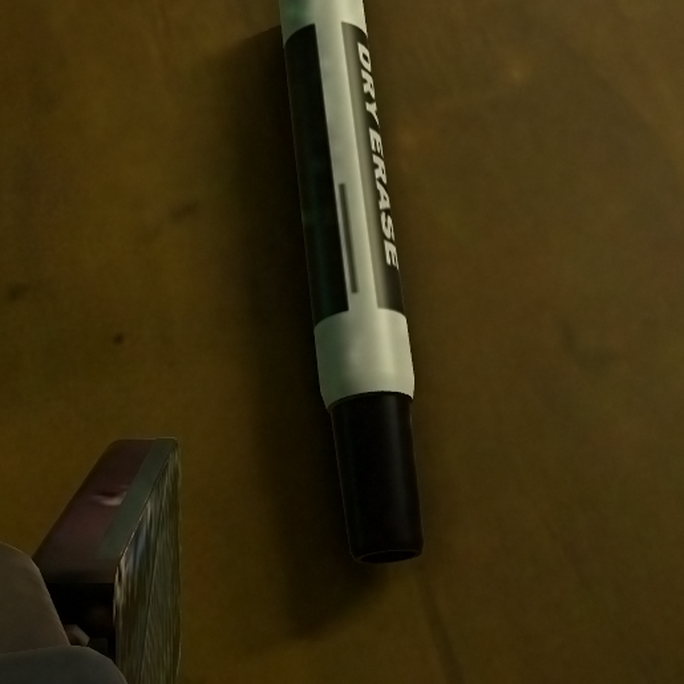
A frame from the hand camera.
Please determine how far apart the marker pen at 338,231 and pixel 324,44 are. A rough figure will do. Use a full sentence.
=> The direct distance between the marker pen at 338,231 and pixel 324,44 works out to 4 centimeters.
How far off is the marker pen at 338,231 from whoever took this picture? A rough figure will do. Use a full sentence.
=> Relative to the camera, the marker pen at 338,231 sits at a depth of 22 centimeters.
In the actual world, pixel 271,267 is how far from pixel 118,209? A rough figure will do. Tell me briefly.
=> The estimated distance from pixel 118,209 to pixel 271,267 is 3 centimeters.
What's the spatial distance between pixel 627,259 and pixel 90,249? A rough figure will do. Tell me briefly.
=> From pixel 627,259 to pixel 90,249 it is 11 centimeters.
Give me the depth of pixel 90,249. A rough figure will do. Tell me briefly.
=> The range from the camera to pixel 90,249 is 24 centimeters.
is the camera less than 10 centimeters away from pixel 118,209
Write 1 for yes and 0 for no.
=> 0
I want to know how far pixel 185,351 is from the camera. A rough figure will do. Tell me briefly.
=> The photo places pixel 185,351 at a depth of 23 centimeters.
